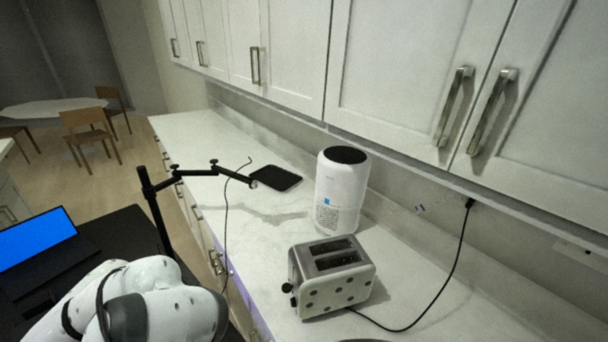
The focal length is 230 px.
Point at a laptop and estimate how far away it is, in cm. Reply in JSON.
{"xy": [32, 247], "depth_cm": 107.3}
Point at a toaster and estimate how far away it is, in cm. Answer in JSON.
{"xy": [338, 258], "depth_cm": 72.1}
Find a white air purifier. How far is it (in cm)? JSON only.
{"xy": [338, 175], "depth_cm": 86.7}
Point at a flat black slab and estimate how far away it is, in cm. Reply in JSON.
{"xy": [275, 178], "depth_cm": 143.5}
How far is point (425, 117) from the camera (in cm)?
49.3
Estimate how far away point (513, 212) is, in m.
0.43
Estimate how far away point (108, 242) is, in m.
1.19
